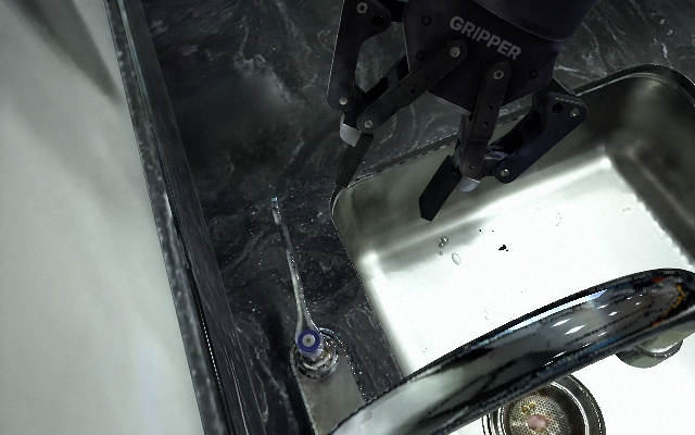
Query: I need to know which is nearer the camera, pixel [599, 124] or the tap lever handle located at [305, 331].
Result: tap lever handle located at [305, 331]
Query: how far the tap lever handle located at [305, 331] from pixel [500, 263]
Measure in cm. Just the number.
Result: 31.2
Query: From the camera, how far is pixel [693, 340]? Measure in cm. Just the number.
Result: 54.3
Query: Does pixel [500, 263] appear closer to the camera than pixel [84, 393] in this picture?
Result: no
Query: Along the viewing direction, how far away is pixel [509, 226]? Measure in cm. Just the number.
Result: 62.7
Query: What depth would a depth sensor at the camera report for pixel [447, 243]? Measure in cm. Just the number.
Result: 62.3
